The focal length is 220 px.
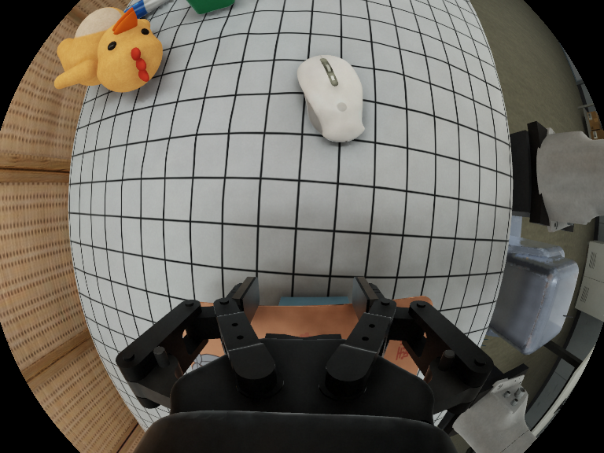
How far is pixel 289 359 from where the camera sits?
0.215ft

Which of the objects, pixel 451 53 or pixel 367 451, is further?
pixel 451 53

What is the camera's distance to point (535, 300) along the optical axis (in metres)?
0.242

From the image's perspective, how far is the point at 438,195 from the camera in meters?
0.213

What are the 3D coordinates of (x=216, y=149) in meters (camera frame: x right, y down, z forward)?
(-0.089, -0.080, 0.207)

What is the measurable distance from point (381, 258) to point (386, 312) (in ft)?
0.446

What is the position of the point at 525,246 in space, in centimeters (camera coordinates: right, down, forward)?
(54.0, 4.8, 32.6)

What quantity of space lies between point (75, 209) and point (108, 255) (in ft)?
0.372

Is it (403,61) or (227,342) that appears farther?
(403,61)

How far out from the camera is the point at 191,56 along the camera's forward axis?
19.4cm

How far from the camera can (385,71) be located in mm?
194

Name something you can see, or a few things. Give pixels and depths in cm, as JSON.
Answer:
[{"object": "white mouse", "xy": [317, 79], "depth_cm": 17.0}, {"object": "yellow plush toy", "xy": [133, 58], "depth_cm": 12.9}]

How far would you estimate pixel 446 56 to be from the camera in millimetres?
189

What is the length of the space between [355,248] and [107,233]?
12.83 inches

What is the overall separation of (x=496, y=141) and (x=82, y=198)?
0.612m

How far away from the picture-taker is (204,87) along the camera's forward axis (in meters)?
0.200

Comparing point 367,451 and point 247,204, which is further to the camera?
point 247,204

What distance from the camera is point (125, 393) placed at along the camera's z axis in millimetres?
257
